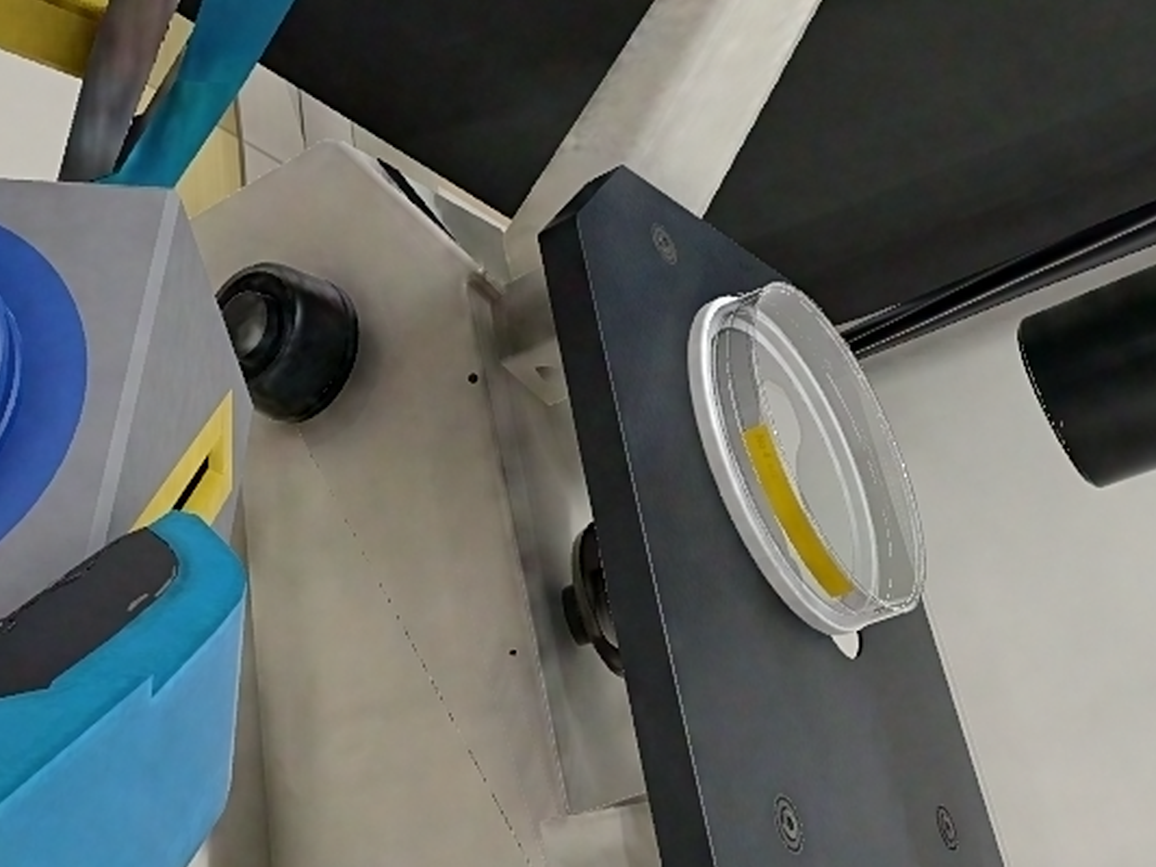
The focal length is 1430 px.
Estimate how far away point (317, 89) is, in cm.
78.6
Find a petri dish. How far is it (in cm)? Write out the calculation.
Pixel: (775, 373)
Edges: (744, 294), (884, 619)
Apparent size = √((884 − 744)² + (619 − 294)²) = 354 px
Real size ≈ 9.0 cm
Depth = focal length × real size ÷ apparent size = 1430 × 9.0 ÷ 354 = 36.4 cm
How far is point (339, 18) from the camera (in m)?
0.741
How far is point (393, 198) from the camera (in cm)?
45.3
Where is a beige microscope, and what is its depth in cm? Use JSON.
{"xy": [486, 406], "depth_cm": 40.6}
